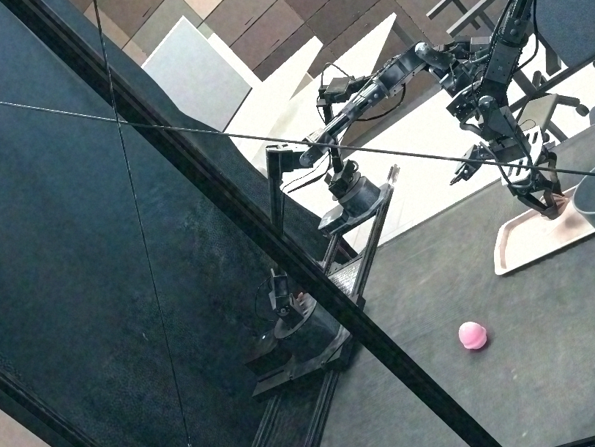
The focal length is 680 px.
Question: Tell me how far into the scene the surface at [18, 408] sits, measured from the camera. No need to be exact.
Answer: 4 feet.

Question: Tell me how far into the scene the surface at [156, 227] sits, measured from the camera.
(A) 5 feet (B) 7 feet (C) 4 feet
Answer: (A) 5 feet

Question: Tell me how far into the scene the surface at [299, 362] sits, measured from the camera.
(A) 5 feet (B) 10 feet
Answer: (A) 5 feet

